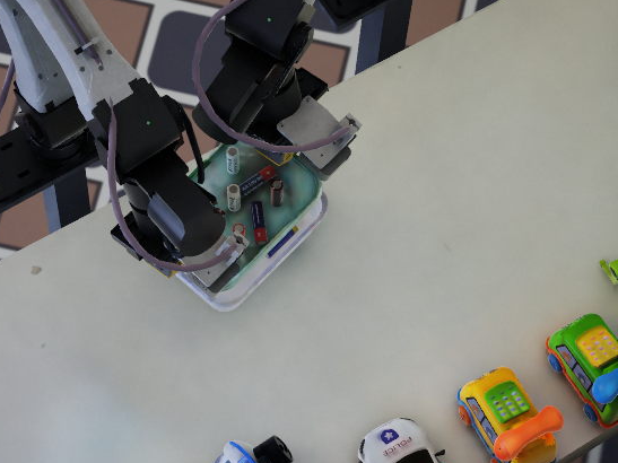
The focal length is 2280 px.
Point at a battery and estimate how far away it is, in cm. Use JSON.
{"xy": [254, 211], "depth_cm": 250.4}
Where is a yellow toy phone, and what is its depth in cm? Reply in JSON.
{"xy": [516, 413], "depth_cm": 243.3}
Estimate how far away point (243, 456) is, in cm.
239.9
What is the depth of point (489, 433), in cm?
245.4
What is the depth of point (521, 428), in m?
2.40
